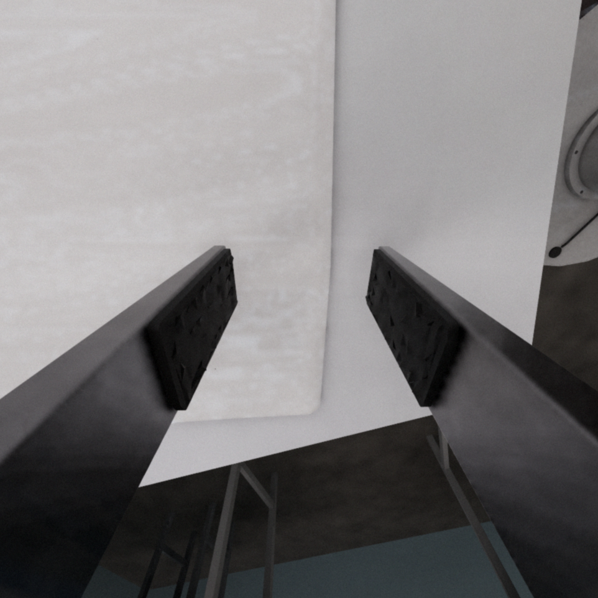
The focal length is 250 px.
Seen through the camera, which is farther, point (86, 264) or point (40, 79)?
point (86, 264)

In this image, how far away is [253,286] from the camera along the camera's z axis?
126 millimetres

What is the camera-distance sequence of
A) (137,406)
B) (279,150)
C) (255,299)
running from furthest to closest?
1. (255,299)
2. (279,150)
3. (137,406)

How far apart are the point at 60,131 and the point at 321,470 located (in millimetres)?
1743

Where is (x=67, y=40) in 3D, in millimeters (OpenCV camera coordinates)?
(-77, -85, 87)

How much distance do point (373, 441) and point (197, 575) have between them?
3.739 ft

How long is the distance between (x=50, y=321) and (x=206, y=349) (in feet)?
0.412

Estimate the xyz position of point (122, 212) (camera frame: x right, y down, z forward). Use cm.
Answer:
(-7.7, -3.7, 11.2)

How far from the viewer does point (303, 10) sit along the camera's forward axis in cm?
8.5

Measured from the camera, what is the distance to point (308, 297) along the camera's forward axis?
13.2 centimetres

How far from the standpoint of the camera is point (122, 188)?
0.108 metres

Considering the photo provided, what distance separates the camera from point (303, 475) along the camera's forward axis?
1455mm

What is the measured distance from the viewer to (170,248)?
0.117m

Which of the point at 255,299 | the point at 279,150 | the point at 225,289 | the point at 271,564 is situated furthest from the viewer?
the point at 271,564

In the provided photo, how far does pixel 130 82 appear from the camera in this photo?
0.092m

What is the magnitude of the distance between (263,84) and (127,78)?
47mm

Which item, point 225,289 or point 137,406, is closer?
point 137,406

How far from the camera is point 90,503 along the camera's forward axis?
3.2 cm

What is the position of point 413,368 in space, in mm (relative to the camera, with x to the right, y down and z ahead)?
(27, 17, 57)

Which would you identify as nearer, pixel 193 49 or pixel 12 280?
pixel 193 49

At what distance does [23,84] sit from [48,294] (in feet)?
0.275

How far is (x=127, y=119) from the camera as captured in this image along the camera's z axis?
0.319ft

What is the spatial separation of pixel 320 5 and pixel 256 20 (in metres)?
0.022
